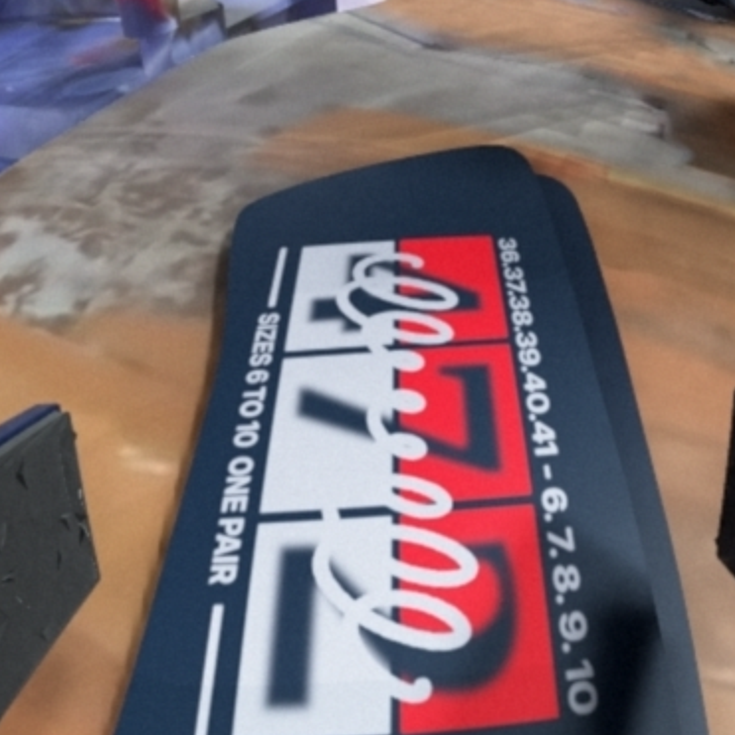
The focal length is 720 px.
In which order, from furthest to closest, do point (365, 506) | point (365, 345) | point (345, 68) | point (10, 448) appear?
point (345, 68) → point (365, 345) → point (365, 506) → point (10, 448)

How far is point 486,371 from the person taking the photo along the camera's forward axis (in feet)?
0.46

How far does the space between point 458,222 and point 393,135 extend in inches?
2.76

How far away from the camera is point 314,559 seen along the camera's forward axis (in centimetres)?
11.1

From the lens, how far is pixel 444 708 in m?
0.09

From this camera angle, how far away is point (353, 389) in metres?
0.14

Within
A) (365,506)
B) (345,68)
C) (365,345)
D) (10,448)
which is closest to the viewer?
(10,448)

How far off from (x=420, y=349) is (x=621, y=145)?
0.13 m

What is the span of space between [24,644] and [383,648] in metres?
0.05

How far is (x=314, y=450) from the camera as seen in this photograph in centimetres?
12.7

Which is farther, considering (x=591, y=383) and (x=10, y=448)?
(x=591, y=383)

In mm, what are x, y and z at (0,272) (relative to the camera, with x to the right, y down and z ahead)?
(-107, -28, 190)

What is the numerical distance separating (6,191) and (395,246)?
0.490 ft

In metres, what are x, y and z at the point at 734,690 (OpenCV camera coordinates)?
(0.058, 0.051, 0.095)

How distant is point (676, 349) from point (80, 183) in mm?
191

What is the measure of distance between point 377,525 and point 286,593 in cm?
1.9

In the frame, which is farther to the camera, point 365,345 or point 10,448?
point 365,345

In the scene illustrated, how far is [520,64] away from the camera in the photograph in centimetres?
28.1

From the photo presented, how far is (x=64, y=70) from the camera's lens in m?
0.36

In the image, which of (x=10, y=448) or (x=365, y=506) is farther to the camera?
(x=365, y=506)

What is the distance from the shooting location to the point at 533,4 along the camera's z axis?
0.35 m

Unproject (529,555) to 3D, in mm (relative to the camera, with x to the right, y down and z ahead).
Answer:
(26, 30, 109)

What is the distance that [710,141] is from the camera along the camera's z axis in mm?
228
